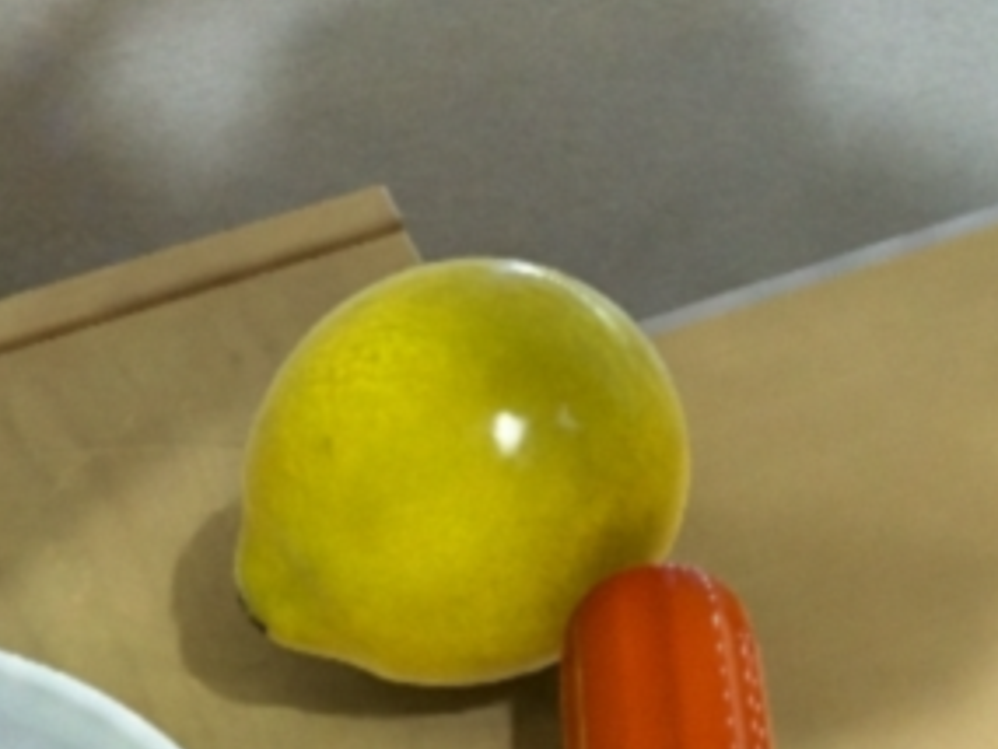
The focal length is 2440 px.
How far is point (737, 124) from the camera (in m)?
0.674
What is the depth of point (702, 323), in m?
0.552
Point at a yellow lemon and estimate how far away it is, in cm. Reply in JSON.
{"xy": [488, 477], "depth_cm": 36.1}
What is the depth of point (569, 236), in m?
0.675
